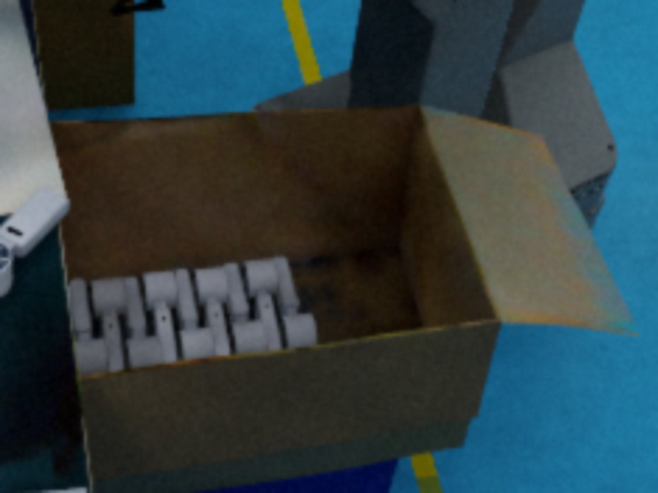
What's the camera's distance to the packed white fan at column 267, row 278, in centimetres? Digits only.
207
Which is nearest the camera out of the spot at column 337, row 424 and the spot at column 589, row 443?
spot at column 337, row 424
farther from camera: the spot at column 278, row 219 or the spot at column 233, row 455?
spot at column 278, row 219
